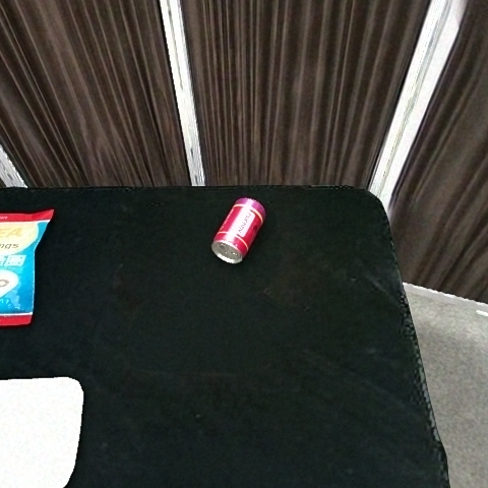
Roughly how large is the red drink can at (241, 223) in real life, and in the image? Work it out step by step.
Physical span ≈ 10.1 cm
Endpoints: (222, 259), (255, 200)
Span in pixels = √((255 - 222)² + (259 - 200)²) = 68 px
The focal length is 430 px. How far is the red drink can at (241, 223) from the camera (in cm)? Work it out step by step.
Distance = focal length · physical span / span in pixels = 430 · 10.1 / 68 = 63.9 cm
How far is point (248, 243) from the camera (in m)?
0.609
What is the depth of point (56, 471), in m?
0.471
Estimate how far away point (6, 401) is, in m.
0.519
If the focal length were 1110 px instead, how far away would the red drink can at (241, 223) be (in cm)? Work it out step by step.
Distance = focal length · physical span / span in pixels = 1110 · 10.1 / 68 = 164.9 cm
